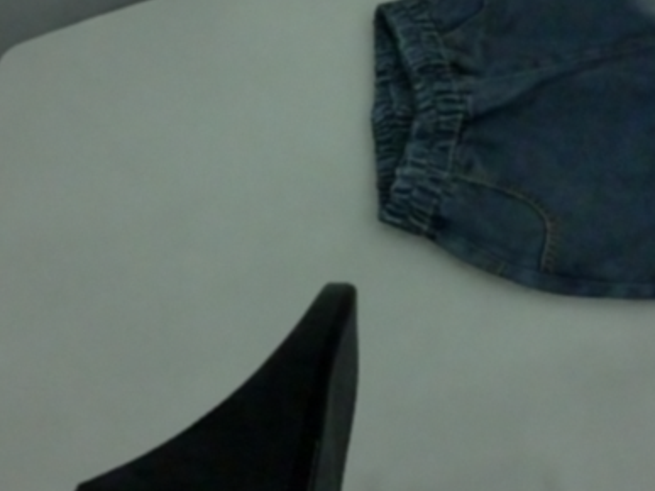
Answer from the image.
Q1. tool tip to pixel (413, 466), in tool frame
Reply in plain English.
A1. Shift 3 centimeters to the left, 25 centimeters down and 18 centimeters forward.

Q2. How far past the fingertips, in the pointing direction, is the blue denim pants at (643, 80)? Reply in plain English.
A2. 37 centimeters along the approach axis.

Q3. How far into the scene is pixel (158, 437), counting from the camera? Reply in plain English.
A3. I'd say 39 centimeters.

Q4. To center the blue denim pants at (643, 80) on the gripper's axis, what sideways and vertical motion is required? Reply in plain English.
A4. To line the gripper up with the blue denim pants at (643, 80) in its own frame, it should move 17 centimeters to the right and 4 centimeters down.

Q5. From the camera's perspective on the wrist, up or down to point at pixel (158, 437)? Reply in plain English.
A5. Down from the camera's view.

